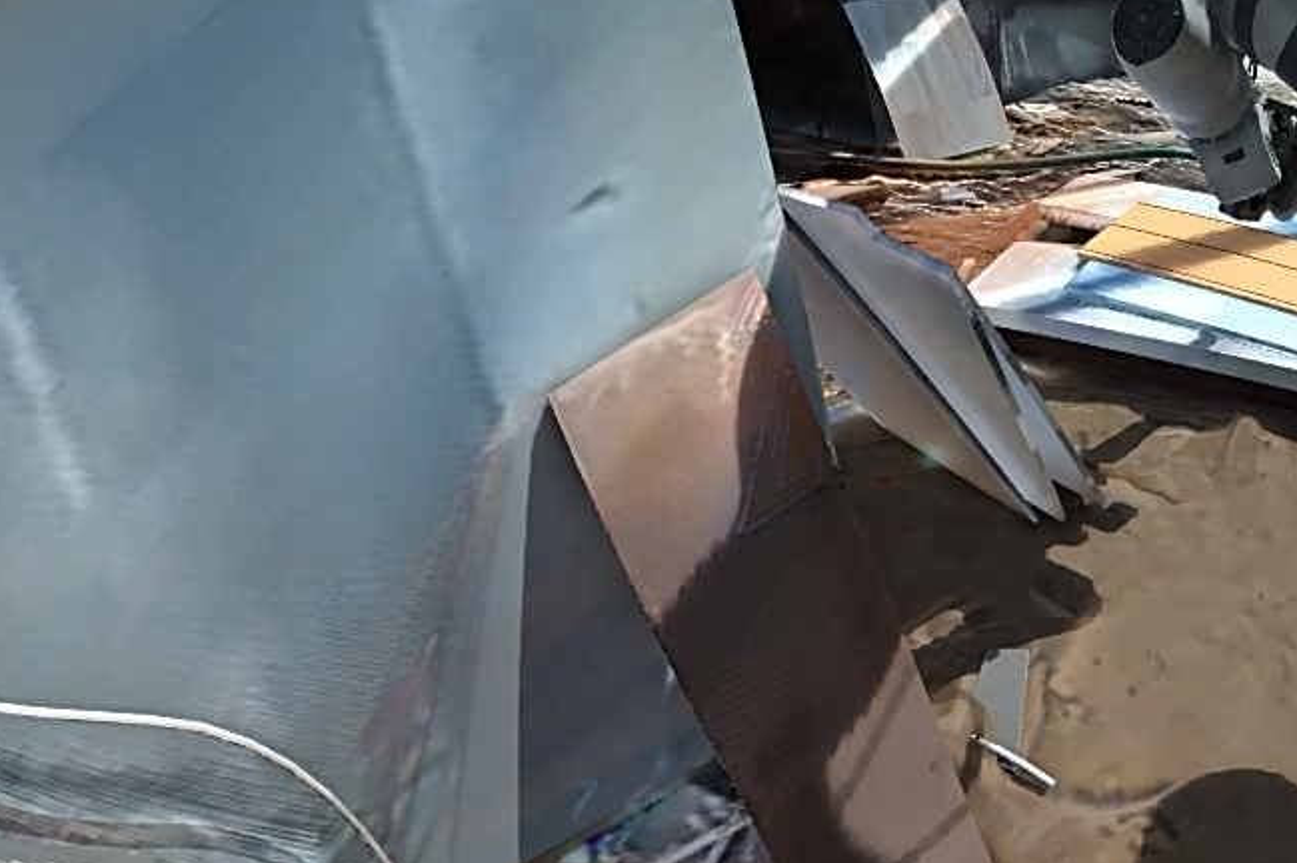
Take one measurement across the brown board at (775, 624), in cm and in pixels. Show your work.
True span ≈ 12.7 cm
Endpoints: (673, 669), (883, 578)
Span in the image = √((883 - 673)² + (669 - 578)²) = 229 px
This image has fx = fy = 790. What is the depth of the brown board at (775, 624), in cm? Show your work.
Distance from the camera = focal length · true span / span in the image = 790 · 12.7 / 229 = 43.8 cm
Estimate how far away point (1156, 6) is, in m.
0.474
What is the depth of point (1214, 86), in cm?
49.8
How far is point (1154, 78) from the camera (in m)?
0.502
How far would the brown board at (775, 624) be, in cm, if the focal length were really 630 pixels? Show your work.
Distance from the camera = focal length · true span / span in the image = 630 · 12.7 / 229 = 34.9 cm
